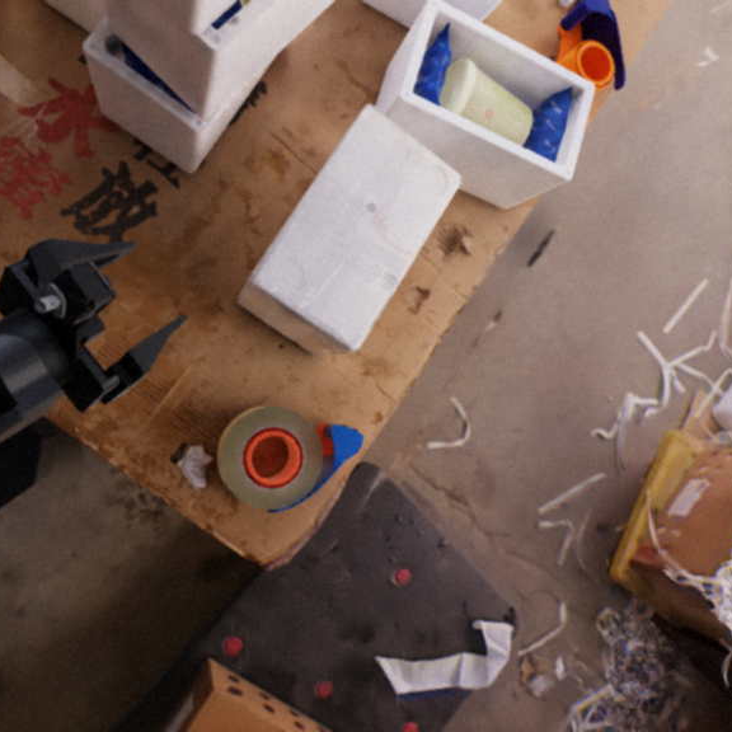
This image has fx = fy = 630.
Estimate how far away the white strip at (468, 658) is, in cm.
150.4
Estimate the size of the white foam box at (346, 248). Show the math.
Real size: about 28.7 cm
Edges: (287, 337), (419, 141)
Size in pixels = sqrt((419 - 287)^2 + (337 - 141)^2) = 236 px
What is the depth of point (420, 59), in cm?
76.7
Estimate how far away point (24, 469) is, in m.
1.206
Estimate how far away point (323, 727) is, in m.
1.383
